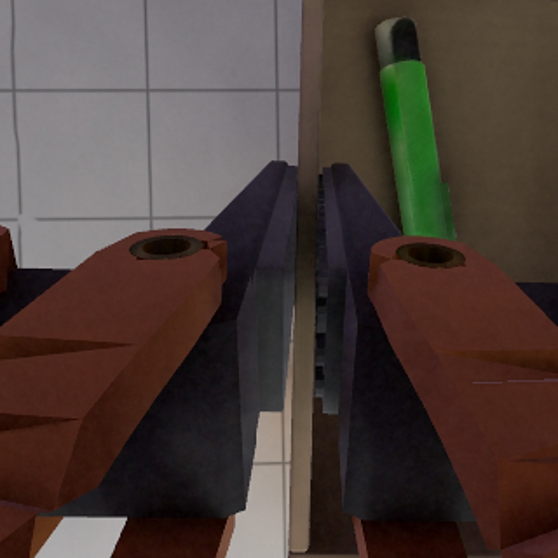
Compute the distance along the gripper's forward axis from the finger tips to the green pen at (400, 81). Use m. 0.113m
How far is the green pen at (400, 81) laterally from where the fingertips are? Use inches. right: 1.6in
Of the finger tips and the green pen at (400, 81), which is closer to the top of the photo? the green pen at (400, 81)
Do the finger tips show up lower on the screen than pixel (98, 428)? no
